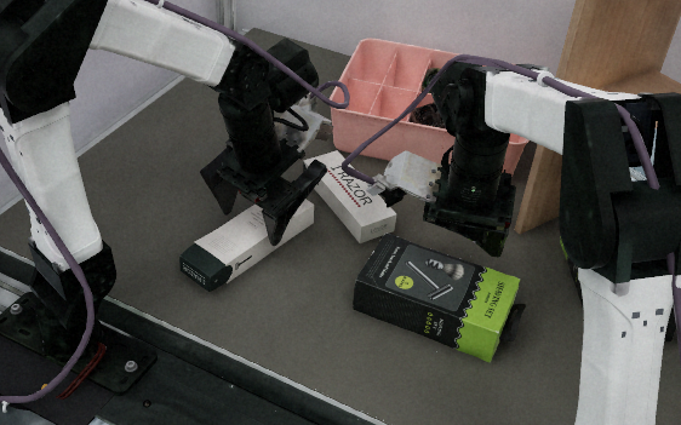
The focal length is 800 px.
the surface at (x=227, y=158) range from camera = 1.018 metres
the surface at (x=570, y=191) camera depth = 0.612 metres
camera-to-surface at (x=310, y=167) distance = 1.021 metres
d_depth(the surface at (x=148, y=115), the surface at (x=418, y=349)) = 0.346 metres
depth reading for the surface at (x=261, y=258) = 1.070 metres
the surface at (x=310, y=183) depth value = 1.009 metres
